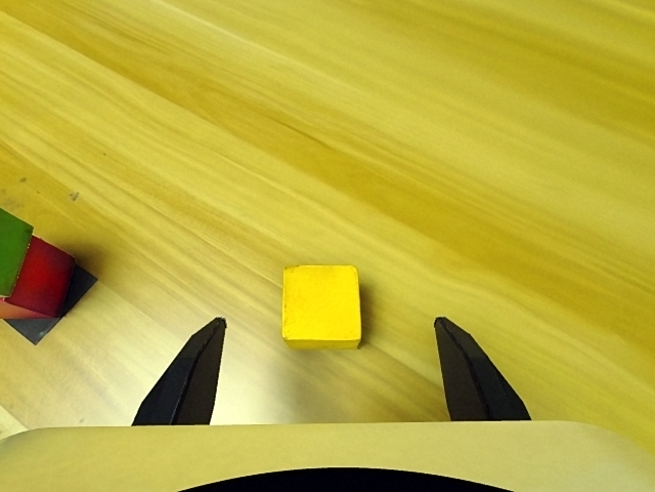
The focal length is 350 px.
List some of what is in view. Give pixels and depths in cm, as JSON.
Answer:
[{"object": "yellow block", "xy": [305, 317], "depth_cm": 17.2}, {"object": "red block", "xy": [45, 272], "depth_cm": 20.0}]

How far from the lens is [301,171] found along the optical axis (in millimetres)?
253

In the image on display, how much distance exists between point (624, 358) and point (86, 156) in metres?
0.375

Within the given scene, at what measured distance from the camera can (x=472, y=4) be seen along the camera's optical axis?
324 millimetres

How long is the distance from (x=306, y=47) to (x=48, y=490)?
340mm

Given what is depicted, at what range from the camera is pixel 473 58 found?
0.297 m

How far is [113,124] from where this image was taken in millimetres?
269

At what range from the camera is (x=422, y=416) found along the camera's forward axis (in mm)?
192

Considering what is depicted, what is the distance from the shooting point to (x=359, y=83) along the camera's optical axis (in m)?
0.286

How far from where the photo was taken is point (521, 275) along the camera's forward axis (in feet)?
0.732

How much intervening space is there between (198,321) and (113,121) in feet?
0.580

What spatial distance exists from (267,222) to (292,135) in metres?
0.074

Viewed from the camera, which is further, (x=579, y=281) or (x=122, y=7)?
(x=122, y=7)

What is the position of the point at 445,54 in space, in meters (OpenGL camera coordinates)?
(0.099, 0.161, -0.299)

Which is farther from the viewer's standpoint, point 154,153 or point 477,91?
point 477,91

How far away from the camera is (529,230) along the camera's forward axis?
236 mm

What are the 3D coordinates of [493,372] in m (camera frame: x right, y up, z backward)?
(0.050, -0.038, -0.106)

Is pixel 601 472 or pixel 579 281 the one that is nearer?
pixel 601 472
